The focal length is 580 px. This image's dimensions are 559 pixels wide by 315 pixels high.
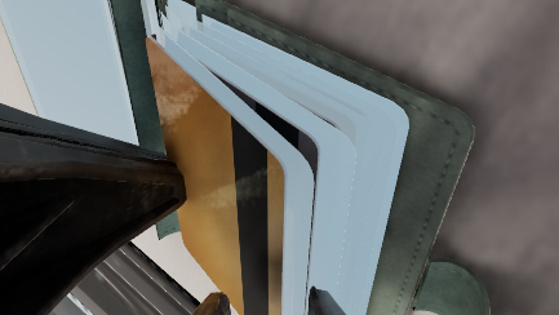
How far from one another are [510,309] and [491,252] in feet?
0.057

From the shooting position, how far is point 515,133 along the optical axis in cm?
10.6

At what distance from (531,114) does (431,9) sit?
0.082ft

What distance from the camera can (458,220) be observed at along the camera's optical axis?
128 mm

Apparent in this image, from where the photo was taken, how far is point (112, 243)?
157mm

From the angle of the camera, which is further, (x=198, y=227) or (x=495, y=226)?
(x=198, y=227)

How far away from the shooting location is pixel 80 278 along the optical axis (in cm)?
15.1

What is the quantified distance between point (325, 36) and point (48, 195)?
7.4 cm

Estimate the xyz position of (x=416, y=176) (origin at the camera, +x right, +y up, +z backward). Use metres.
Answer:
(0.029, -0.004, -0.123)

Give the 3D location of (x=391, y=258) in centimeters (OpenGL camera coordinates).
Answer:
(2.8, -2.5, -14.5)

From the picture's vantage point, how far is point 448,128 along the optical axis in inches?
4.33

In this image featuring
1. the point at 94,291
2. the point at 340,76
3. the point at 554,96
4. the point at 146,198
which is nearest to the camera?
the point at 554,96

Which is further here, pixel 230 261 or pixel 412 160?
pixel 230 261

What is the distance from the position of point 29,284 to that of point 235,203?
0.057 m

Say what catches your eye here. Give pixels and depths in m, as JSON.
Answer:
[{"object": "gold card", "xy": [249, 185], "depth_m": 0.127}]

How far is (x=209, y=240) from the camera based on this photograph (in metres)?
0.171

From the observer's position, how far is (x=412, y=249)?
138mm

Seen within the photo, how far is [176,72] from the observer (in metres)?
0.133
